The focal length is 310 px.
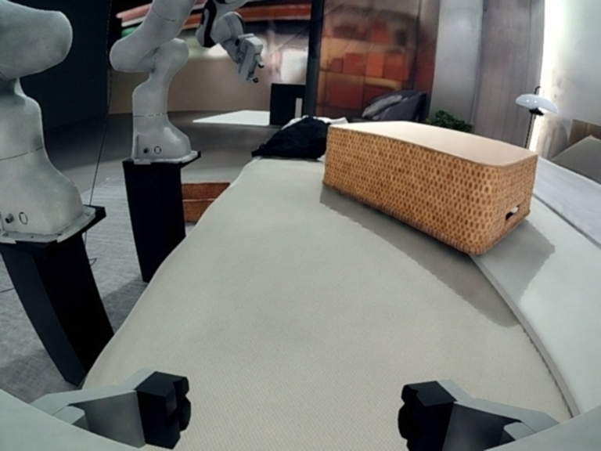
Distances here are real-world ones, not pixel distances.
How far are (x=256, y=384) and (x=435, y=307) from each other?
21.8cm

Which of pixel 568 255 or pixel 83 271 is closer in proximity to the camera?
pixel 568 255

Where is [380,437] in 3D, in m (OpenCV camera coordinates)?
(0.062, 0.163, 0.190)

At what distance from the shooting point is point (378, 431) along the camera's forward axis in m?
0.195

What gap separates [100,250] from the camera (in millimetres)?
1184

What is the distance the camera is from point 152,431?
0.202 feet

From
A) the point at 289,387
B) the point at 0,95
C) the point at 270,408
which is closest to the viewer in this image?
the point at 270,408

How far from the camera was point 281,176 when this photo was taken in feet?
2.389

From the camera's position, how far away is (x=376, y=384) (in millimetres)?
234

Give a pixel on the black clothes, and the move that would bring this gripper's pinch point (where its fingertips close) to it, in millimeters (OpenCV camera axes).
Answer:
(313,138), offset (40, -314, 808)

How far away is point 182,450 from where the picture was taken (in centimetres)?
16.9

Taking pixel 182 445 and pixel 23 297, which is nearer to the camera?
pixel 182 445

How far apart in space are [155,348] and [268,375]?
0.426 feet

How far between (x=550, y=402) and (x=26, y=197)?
75.3 cm

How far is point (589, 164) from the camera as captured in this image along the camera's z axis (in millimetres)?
1075

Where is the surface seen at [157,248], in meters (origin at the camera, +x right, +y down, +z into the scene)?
(-0.485, 0.078, 0.958)

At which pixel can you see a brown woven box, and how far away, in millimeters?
(456, 167), 390 millimeters

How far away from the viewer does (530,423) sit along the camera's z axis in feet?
0.139

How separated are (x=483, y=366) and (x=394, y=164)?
1.156ft
